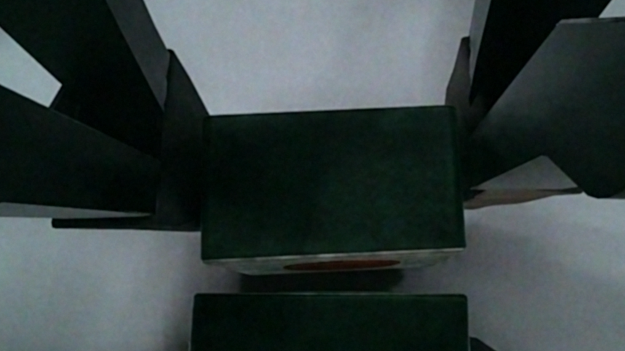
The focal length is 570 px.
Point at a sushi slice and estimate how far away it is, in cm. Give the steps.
Position in the image: (292, 211)
Edges: (200, 196), (461, 184)
Size in the image = √((461 - 200)² + (196 - 184)²) = 261 px
Real size ≈ 3.6 cm
Depth = focal length · real size / size in the image = 570 · 3.6 / 261 = 7.9 cm
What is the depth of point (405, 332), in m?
0.07
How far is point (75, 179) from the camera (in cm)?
5.8
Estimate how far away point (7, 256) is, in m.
0.12
